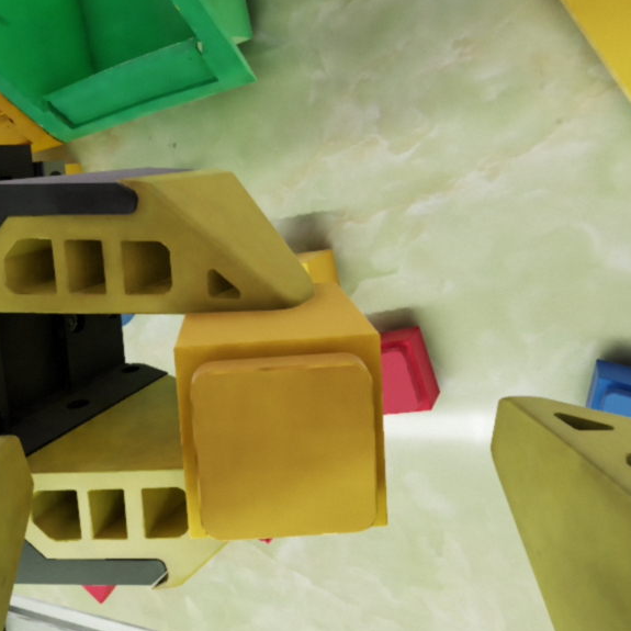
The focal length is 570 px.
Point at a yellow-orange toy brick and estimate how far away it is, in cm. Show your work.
Position in the image: (254, 390)
Edges: (274, 310), (289, 536)
Size in the image = √((289 - 274)² + (536 - 310)²) = 226 px
True size ≈ 3.5 cm
Distance from the camera = focal length · true size / size in the image = 570 · 3.5 / 226 = 8.8 cm
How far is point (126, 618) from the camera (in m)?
0.393
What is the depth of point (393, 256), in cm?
25.9
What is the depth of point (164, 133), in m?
0.311
